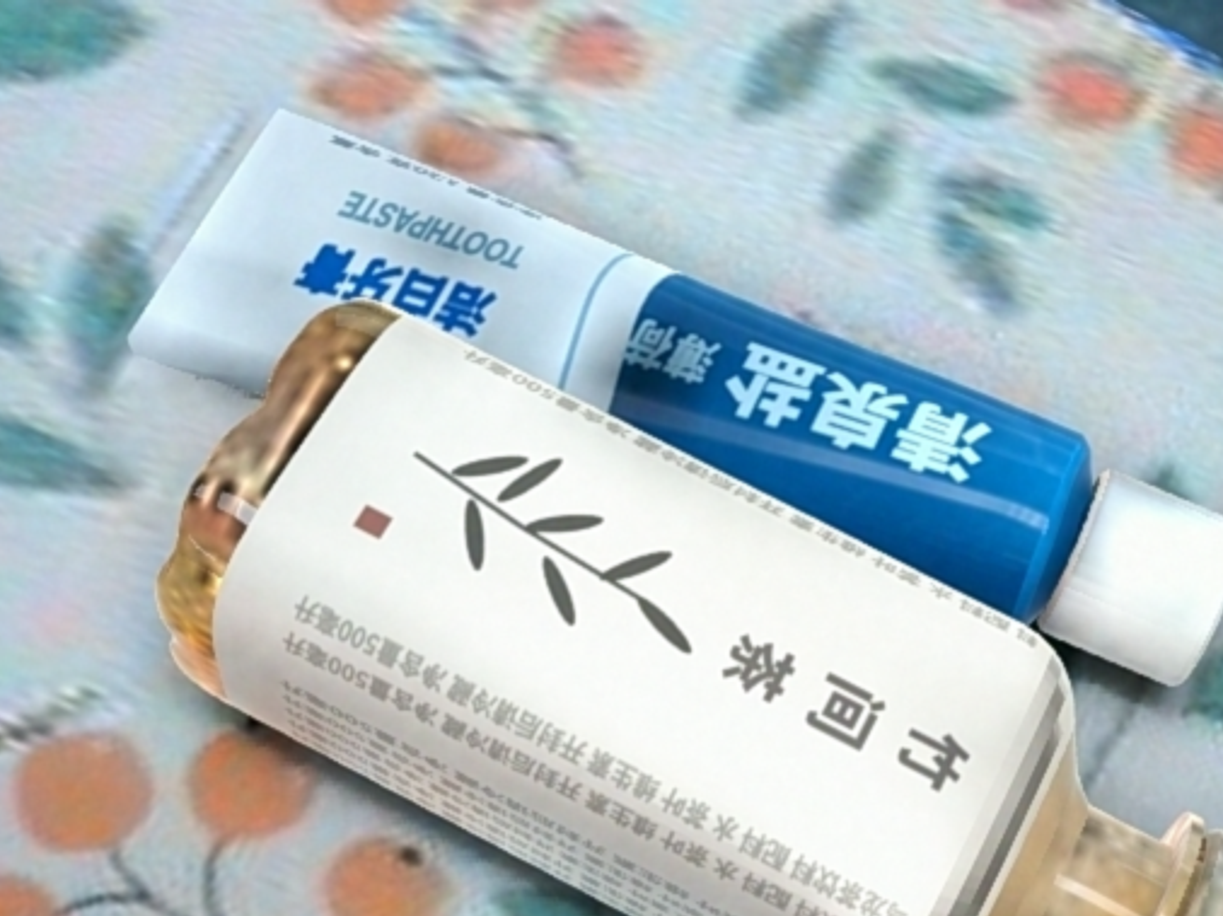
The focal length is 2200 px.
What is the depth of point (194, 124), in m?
0.416
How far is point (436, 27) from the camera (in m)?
0.430
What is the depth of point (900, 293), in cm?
41.6
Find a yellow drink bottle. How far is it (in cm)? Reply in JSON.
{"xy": [847, 859], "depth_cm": 30.7}
